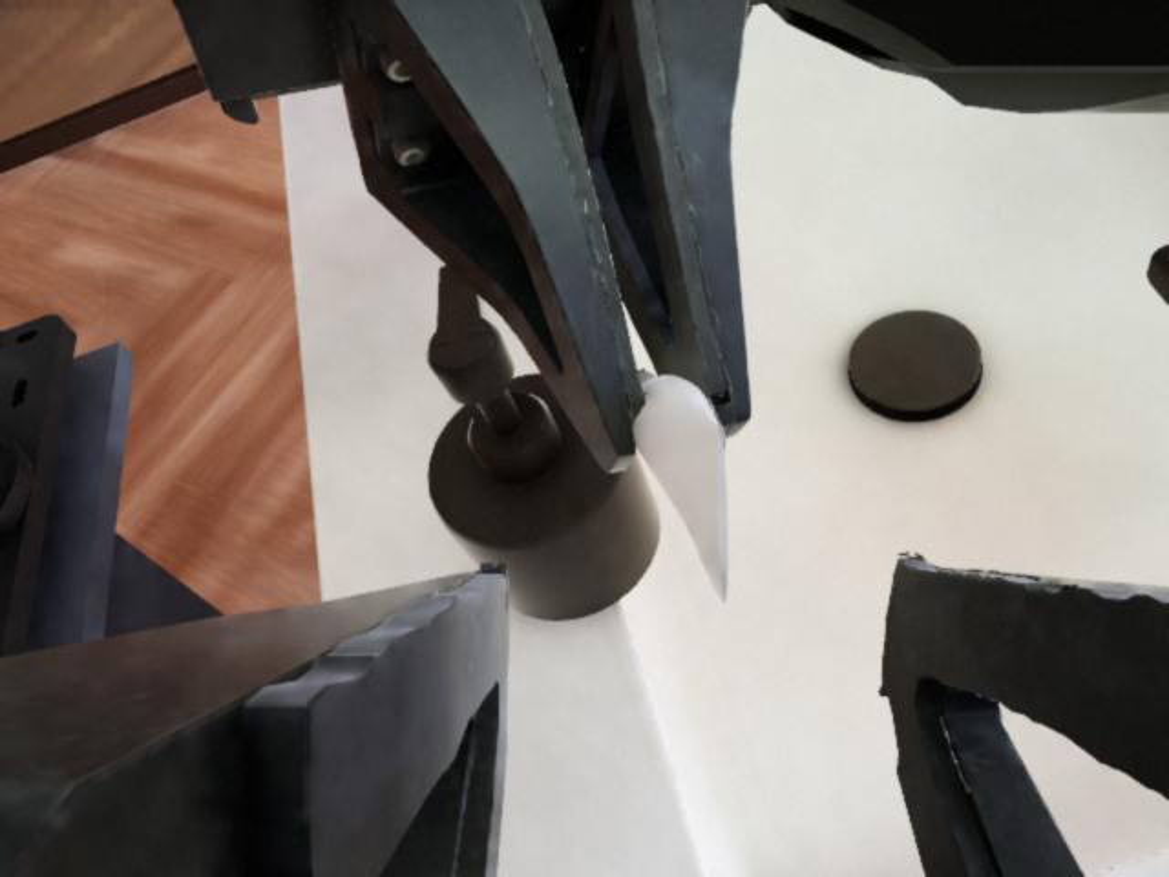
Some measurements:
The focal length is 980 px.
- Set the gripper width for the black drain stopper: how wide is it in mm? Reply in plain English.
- The width across the black drain stopper works out to 65 millimetres.
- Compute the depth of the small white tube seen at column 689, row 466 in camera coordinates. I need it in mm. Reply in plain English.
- The small white tube seen at column 689, row 466 sits 103 millimetres from the camera.
